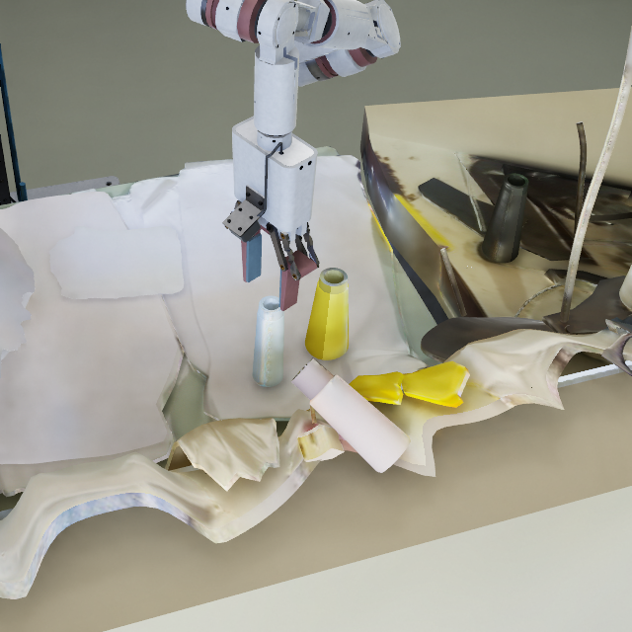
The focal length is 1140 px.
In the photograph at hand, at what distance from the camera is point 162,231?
4.931ft

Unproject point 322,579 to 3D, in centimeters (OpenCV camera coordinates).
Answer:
(0.6, 24.0, 103.9)

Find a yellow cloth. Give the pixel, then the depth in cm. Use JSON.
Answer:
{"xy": [450, 388], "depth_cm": 112.9}

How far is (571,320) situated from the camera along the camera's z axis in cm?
135.2

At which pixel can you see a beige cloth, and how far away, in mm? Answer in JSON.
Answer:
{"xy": [215, 447], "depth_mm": 1066}

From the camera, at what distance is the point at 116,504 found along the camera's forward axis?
1.020 meters

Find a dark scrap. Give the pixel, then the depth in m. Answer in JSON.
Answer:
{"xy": [459, 208], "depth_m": 1.557}

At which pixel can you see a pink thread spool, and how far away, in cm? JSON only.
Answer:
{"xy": [362, 422], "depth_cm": 107.0}

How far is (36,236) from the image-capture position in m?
1.476

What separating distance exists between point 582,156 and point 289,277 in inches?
20.36

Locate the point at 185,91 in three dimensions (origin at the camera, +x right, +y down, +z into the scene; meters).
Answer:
(-0.350, -0.601, 3.052)

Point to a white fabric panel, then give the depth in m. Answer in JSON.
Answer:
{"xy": [101, 276], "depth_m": 1.431}

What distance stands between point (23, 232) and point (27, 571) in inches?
24.19

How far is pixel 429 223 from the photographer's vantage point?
153.6 centimetres

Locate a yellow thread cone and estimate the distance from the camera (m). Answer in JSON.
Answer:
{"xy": [324, 341], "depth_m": 1.337}

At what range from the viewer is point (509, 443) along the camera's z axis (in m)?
1.148

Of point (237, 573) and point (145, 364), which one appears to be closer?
point (237, 573)

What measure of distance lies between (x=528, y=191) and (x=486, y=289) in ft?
0.678

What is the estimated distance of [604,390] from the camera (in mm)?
1208

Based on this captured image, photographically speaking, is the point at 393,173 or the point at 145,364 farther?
the point at 393,173

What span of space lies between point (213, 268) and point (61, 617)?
23.34 inches

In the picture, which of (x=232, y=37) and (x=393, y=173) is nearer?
(x=232, y=37)

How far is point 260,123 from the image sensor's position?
106.0 cm
